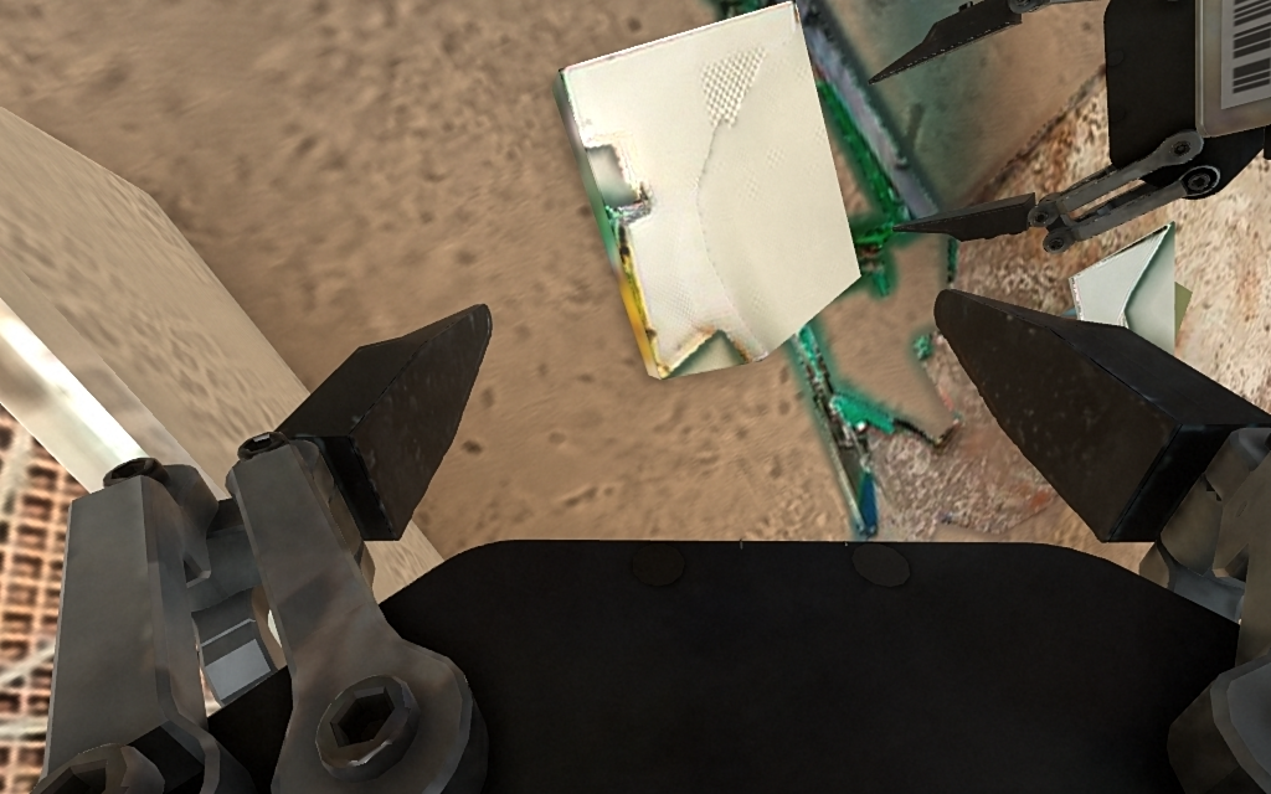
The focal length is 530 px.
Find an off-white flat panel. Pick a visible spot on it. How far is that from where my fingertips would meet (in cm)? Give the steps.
Where the fingertips would meet: at (703, 288), depth ≈ 13.1 cm
Off-white flat panel: at (679, 189), depth ≈ 26.9 cm
Ahead = object depth - fingertip depth = 26.9 - 13.1 = 13.8 cm
Right of the fingertips ≈ 0.6 cm
Down from the fingertips ≈ -7.9 cm
Total distance = √(ahead² + right² + down²) = √(13.8² + 0.6² + (-7.9)²) = 15.9 cm
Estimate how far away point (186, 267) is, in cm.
21.2
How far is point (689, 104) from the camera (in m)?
0.264
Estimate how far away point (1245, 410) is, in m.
0.064
